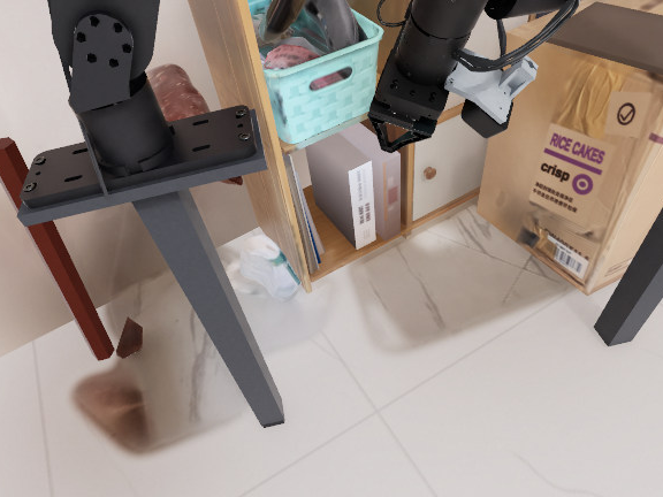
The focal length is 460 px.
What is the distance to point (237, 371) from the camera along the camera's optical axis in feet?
2.11

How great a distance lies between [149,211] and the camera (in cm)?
40.8

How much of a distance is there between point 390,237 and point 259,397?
444mm

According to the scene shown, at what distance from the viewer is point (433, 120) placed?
46.3 cm

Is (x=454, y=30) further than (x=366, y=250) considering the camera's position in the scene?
No

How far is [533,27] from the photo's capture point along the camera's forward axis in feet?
2.58

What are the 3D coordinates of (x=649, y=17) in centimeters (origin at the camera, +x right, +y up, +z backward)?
(48.5, 35.4, -74.1)

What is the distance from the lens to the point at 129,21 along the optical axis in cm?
28.8

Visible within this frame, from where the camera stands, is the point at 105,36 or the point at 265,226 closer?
the point at 105,36

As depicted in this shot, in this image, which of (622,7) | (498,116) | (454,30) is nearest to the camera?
(454,30)

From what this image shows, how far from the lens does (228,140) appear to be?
14.89 inches

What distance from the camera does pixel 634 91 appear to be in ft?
2.17

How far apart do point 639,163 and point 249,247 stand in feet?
2.13

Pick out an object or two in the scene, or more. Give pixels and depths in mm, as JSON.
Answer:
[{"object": "puzzle box", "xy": [348, 200], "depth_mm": 886}]

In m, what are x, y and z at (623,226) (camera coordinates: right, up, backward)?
(0.474, 0.036, -0.787)

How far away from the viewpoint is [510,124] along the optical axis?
87.6cm

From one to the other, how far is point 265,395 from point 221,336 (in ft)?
0.61

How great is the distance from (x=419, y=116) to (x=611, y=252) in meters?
0.57
